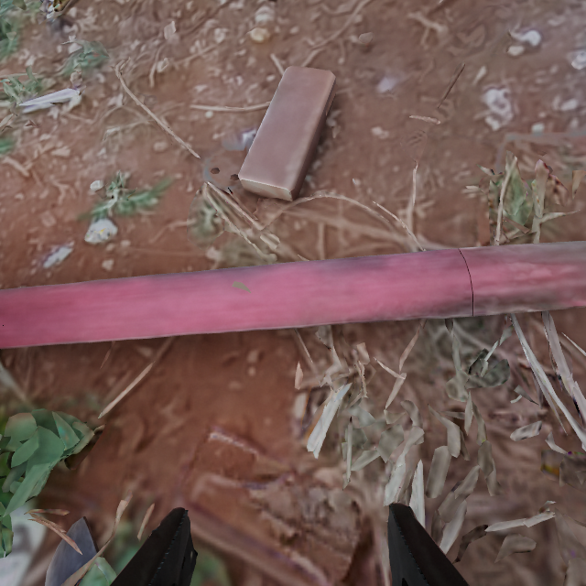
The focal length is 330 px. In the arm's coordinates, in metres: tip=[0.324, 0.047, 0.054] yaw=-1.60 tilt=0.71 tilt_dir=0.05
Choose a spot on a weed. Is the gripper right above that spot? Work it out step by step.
Weed: at (24, 436)
Going straight down, the gripper lands at: (307, 459)
Offset right in the picture ≈ -0.162 m
Offset up in the picture ≈ 0.017 m
Picture right, in the arm's axes = (cos(yaw), sin(yaw)) = (cos(-1.60), sin(-1.60)) = (-0.029, -1.000)
Picture up, in the arm's axes = (-sin(yaw), cos(yaw)) = (1.000, -0.029)
Move = offset right * picture right + offset up * picture up = -0.162 * (-0.029, -1.000) + 0.017 * (1.000, -0.029) = (0.022, 0.162) m
Goal = tip + move = (0.324, 0.047) + (0.022, 0.162) = (0.346, 0.209) m
Length of the move = sqrt(0.022^2 + 0.162^2) = 0.163 m
Lined up (within 0.02 m)? 0.163 >= 0.02, so no
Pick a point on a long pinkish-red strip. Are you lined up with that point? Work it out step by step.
Long pinkish-red strip: at (349, 291)
Going straight down, the gripper lands at: (307, 459)
Offset right in the picture ≈ 0.028 m
Offset up in the picture ≈ 0.092 m
Picture right, in the arm's axes = (cos(yaw), sin(yaw)) = (cos(-1.60), sin(-1.60)) = (-0.029, -1.000)
Picture up, in the arm's axes = (-sin(yaw), cos(yaw)) = (1.000, -0.029)
Move = offset right * picture right + offset up * picture up = 0.028 * (-0.029, -1.000) + 0.092 * (1.000, -0.029) = (0.091, -0.031) m
Goal = tip + move = (0.324, 0.047) + (0.091, -0.031) = (0.415, 0.016) m
Length of the move = sqrt(0.091^2 + (-0.031)^2) = 0.096 m
Lined up (within 0.02 m)? 0.096 >= 0.02, so no
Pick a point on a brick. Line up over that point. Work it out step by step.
Brick: at (289, 143)
Going straight down, the gripper lands at: (307, 459)
Offset right in the picture ≈ -0.005 m
Offset up in the picture ≈ 0.219 m
Picture right, in the arm's axes = (cos(yaw), sin(yaw)) = (cos(-1.60), sin(-1.60)) = (-0.029, -1.000)
Picture up, in the arm's axes = (-sin(yaw), cos(yaw)) = (1.000, -0.029)
Move = offset right * picture right + offset up * picture up = -0.005 * (-0.029, -1.000) + 0.219 * (1.000, -0.029) = (0.219, -0.001) m
Goal = tip + move = (0.324, 0.047) + (0.219, -0.001) = (0.543, 0.046) m
Length of the move = sqrt(0.219^2 + (-0.001)^2) = 0.219 m
Lined up already (within 0.02 m)? 0.219 >= 0.02, so no
